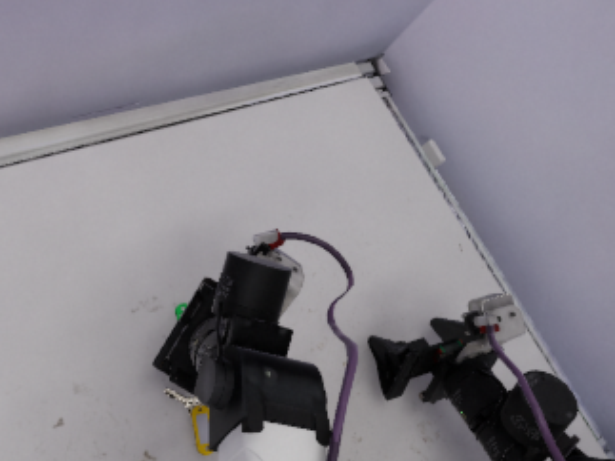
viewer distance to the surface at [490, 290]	106 centimetres
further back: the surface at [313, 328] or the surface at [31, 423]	The surface at [313, 328]
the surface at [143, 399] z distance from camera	74 centimetres
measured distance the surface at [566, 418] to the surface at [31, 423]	51 centimetres
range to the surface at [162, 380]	76 centimetres
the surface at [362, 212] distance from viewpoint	100 centimetres
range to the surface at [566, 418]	72 centimetres
